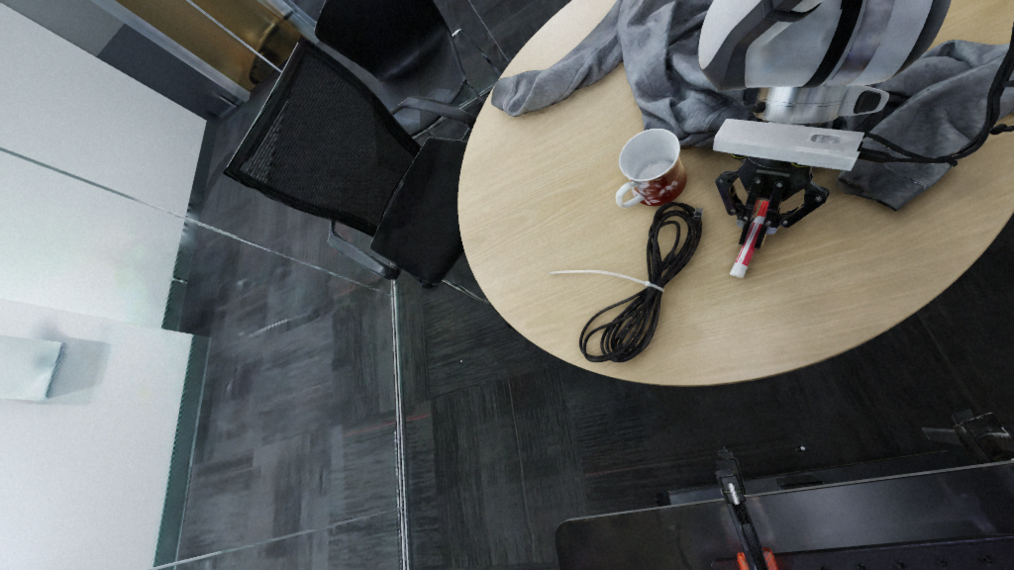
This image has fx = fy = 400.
Q1. will need to grip the red mug at x=646, y=160, how wide is it
I need it in centimetres.
A1. 9.6

Q2. Find the depth of the black coiled cable. I need it in centimetres.
A2. 62.1

Q3. For my depth test, please say which of the chair at x=338, y=162 and the red mug at x=646, y=160 is the farther object.
A3. chair

